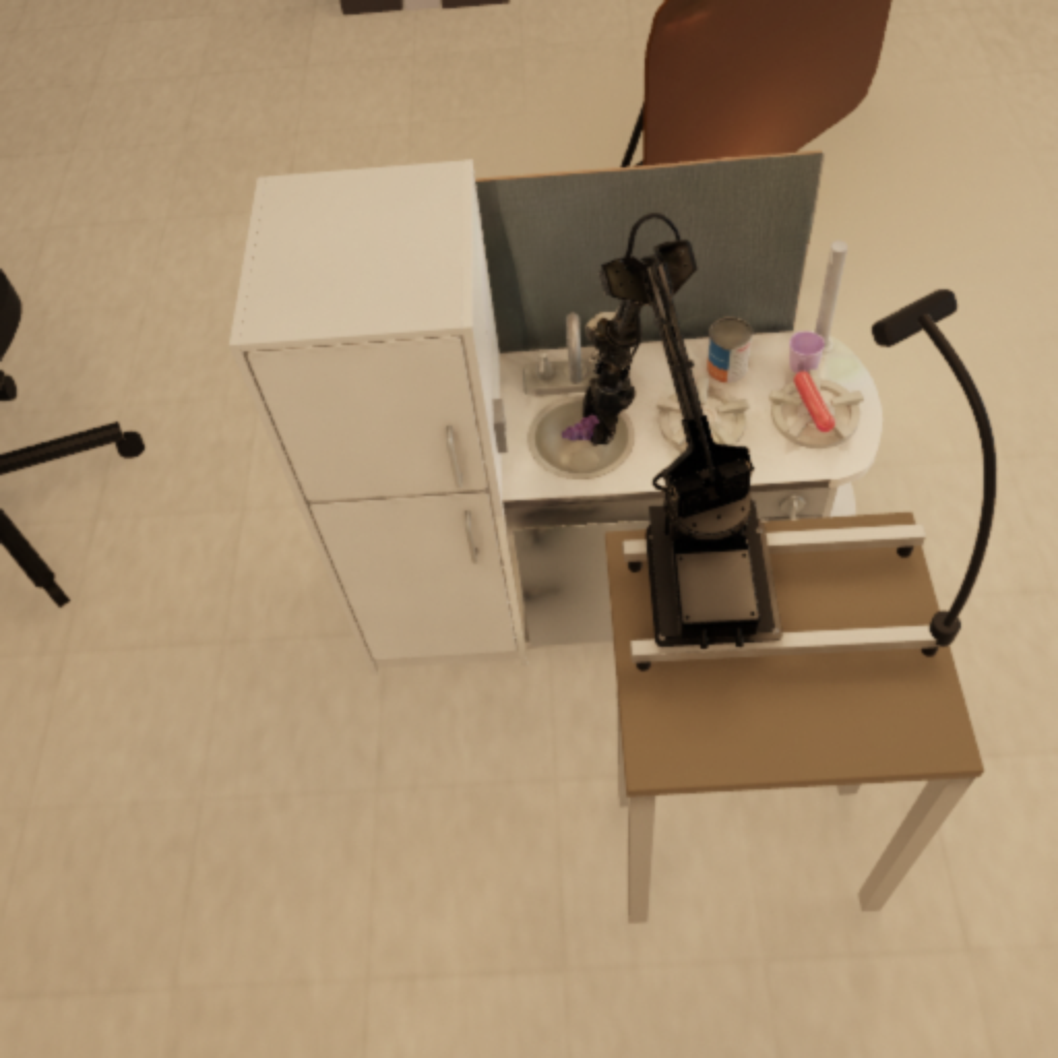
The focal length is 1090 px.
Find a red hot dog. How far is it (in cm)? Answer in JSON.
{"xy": [806, 385], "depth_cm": 161.2}
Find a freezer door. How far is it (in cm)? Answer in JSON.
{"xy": [379, 391], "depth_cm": 136.3}
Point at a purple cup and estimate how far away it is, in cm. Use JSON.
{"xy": [800, 358], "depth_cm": 163.6}
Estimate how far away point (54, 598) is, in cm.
210.1
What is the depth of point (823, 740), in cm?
124.7
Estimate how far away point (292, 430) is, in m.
1.421
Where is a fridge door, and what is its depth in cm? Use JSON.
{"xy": [399, 567], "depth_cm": 170.3}
